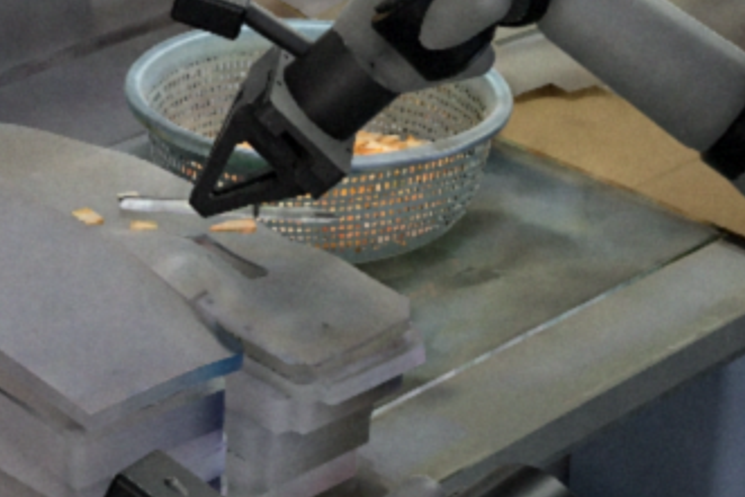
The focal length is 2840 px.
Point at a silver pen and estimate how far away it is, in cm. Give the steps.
Position in the image: (329, 217)
Opposite edges: (234, 210), (341, 217)
Size in the image = sqrt((341 - 234)^2 + (217 - 210)^2) = 107 px
Actual size: about 6.4 cm
Depth = focal length * actual size / size in the image = 2840 * 6.4 / 107 = 169.9 cm
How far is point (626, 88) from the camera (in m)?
1.562
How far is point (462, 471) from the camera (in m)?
1.713
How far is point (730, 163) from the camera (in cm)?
156.0
